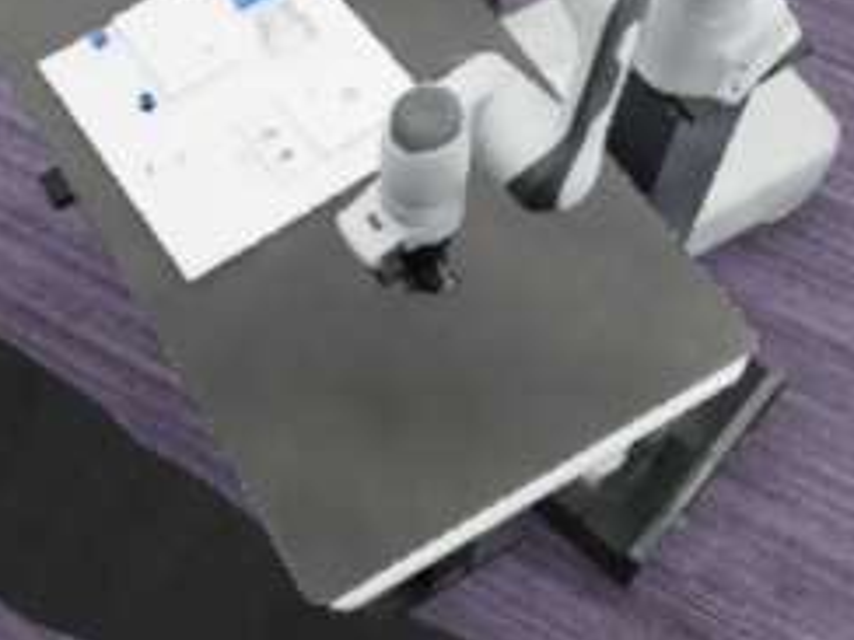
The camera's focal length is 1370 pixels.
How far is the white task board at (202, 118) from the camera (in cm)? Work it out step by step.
Real size ≈ 38.2 cm
Opposite edges: (113, 174), (359, 23)
Size in the image = sqrt((359 - 113)^2 + (174 - 23)^2) = 289 px
Distance = focal length * real size / size in the image = 1370 * 38.2 / 289 = 181.1 cm
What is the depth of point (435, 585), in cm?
213.7
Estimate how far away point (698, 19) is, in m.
1.630
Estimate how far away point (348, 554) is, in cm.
145.6
